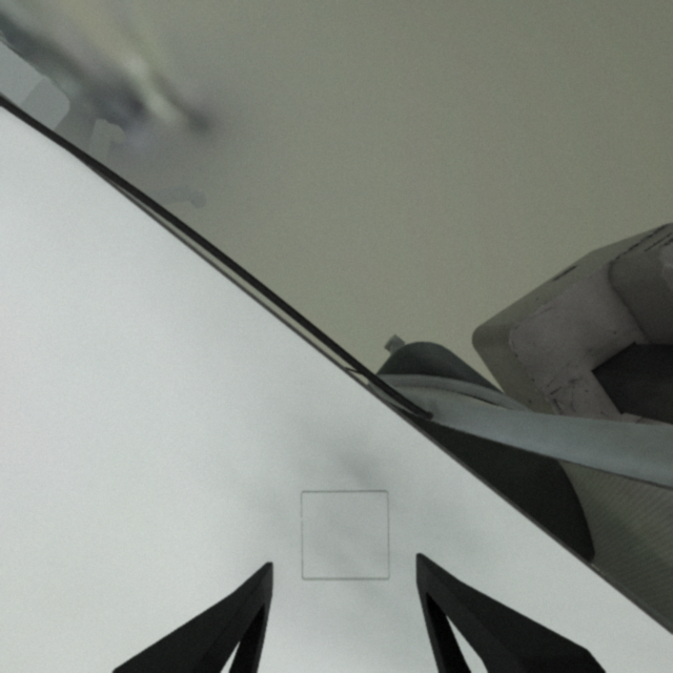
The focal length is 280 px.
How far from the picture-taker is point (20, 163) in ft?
0.557

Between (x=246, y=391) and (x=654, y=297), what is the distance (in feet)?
2.754

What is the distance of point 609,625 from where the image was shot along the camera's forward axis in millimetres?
161

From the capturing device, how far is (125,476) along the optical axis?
0.166m

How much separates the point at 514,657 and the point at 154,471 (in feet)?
0.591

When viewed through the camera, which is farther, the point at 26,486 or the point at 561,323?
the point at 561,323

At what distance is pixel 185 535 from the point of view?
0.540 ft

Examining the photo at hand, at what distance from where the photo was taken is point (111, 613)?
6.47 inches

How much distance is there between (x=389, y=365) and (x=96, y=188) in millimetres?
400

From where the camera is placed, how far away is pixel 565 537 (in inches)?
17.51

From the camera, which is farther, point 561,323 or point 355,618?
point 561,323

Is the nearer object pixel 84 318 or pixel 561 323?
pixel 84 318

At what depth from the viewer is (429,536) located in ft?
0.534

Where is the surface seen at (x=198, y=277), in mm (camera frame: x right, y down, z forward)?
(-83, -36, 167)

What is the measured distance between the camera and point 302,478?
0.164 m

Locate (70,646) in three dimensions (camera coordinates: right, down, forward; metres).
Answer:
(-0.156, 0.182, 0.164)

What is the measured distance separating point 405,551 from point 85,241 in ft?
0.868
